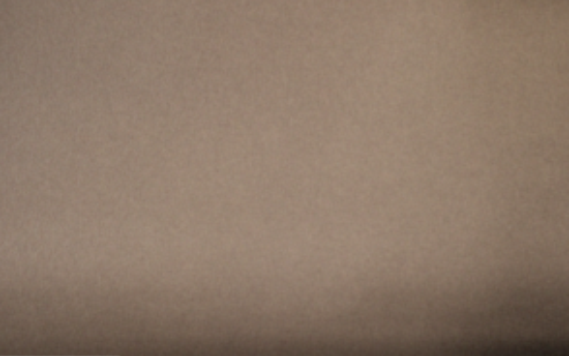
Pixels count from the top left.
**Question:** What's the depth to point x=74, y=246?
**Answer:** 308 mm

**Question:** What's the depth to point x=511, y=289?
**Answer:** 319 mm

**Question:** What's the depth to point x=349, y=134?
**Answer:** 316 mm

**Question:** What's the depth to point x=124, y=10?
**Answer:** 311 mm

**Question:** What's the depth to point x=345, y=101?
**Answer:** 316 mm

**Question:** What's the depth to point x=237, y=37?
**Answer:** 314 mm

